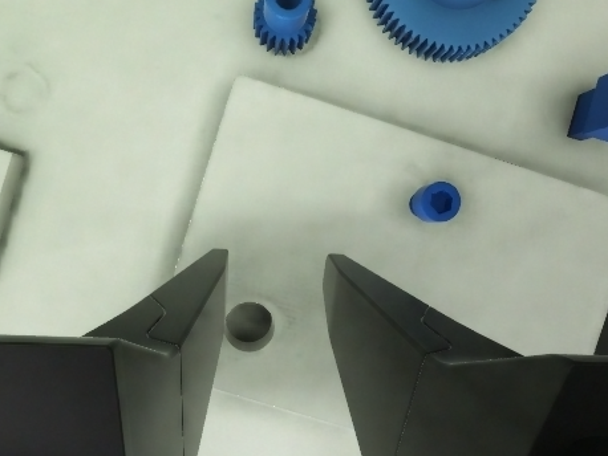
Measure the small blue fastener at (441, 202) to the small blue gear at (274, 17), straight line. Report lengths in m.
0.081 m
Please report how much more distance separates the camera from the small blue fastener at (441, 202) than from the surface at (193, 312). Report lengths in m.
0.077 m
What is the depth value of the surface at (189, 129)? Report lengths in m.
0.157 m
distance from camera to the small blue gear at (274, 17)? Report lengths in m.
0.144 m
